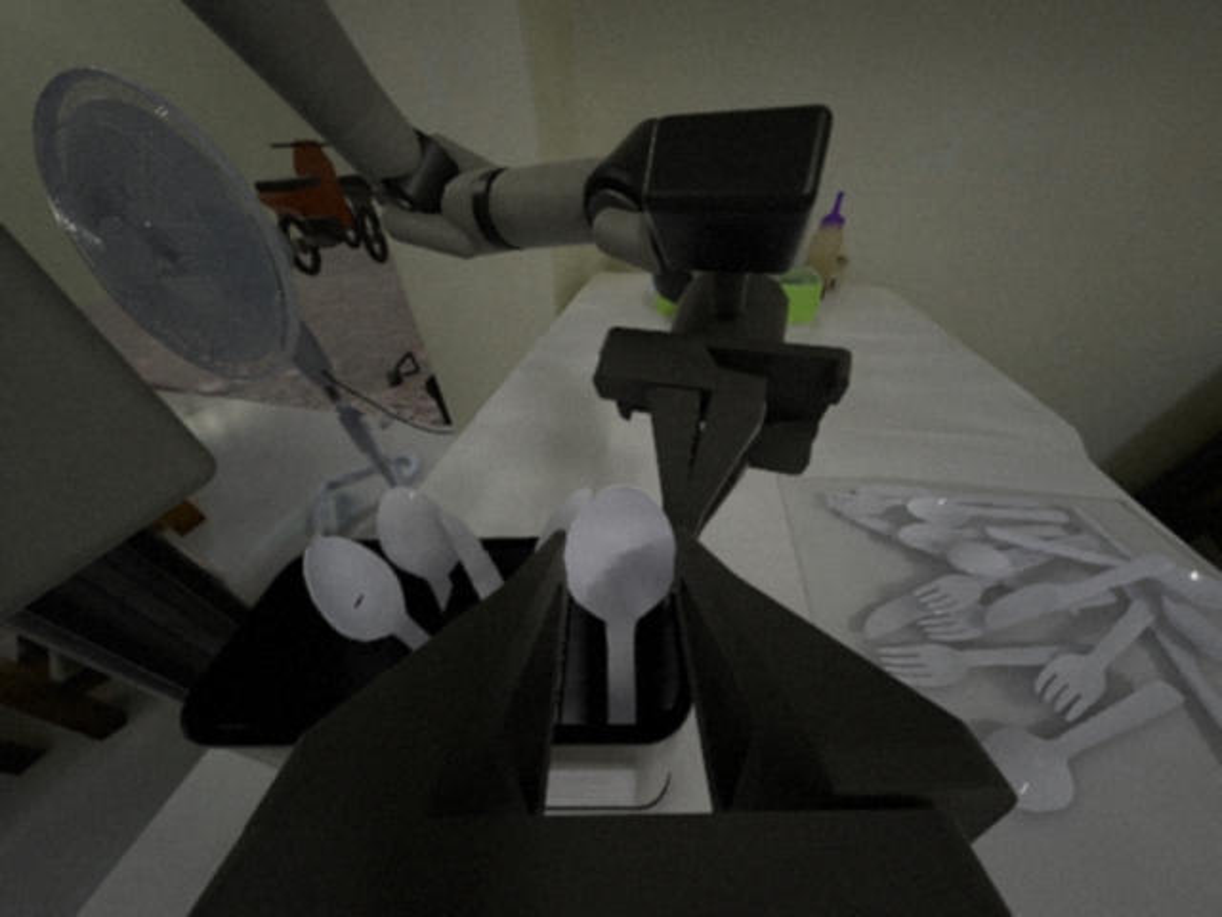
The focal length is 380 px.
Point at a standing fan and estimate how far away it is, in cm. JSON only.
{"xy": [132, 241], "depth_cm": 56.5}
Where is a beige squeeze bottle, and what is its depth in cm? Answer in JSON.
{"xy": [821, 243], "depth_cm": 74.7}
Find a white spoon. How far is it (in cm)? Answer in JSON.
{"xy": [615, 587], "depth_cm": 12.4}
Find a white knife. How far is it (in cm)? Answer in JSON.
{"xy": [484, 568], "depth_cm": 17.6}
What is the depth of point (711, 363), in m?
0.157
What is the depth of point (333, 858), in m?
0.034
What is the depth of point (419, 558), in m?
0.170
